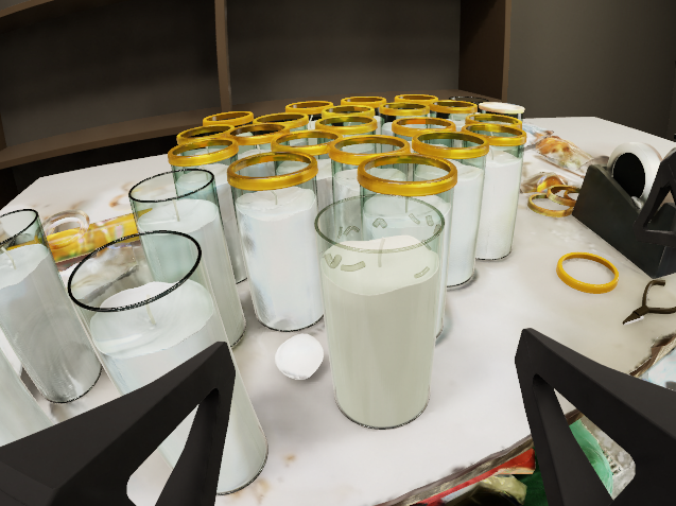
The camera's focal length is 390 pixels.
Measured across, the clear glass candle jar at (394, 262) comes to 6.4 cm.
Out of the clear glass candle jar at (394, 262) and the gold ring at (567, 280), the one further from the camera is the gold ring.
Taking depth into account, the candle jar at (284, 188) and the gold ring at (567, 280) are 30.1 cm apart.
